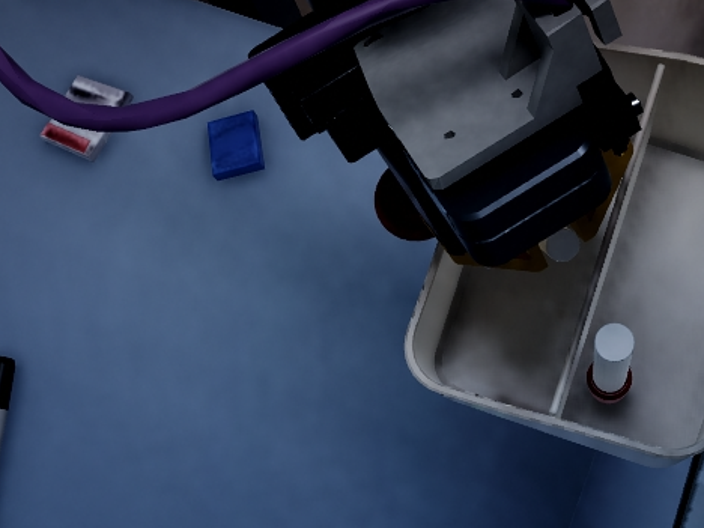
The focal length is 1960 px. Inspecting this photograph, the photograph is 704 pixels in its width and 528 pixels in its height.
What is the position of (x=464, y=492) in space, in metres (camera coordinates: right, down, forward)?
(0.063, 0.129, 1.107)

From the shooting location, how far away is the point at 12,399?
3.757ft

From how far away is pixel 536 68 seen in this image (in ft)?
1.63

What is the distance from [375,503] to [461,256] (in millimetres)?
545

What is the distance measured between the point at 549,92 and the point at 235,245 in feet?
2.21

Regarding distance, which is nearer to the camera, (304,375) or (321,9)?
(321,9)

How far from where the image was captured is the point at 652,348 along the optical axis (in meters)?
0.70

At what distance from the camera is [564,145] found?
49.2 cm

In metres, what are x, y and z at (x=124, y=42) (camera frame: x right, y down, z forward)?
(-0.137, -0.133, 1.178)

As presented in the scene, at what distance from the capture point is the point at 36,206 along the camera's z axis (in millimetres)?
1165

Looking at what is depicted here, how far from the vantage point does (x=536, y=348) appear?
0.70 m

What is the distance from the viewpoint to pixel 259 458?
1123 mm

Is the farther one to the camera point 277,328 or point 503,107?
point 277,328

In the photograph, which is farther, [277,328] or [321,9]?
[277,328]

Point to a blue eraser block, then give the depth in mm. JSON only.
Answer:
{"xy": [241, 142], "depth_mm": 1139}

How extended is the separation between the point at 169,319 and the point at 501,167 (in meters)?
0.67

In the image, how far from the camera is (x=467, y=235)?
1.631 ft

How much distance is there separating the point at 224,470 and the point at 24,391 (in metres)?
0.13
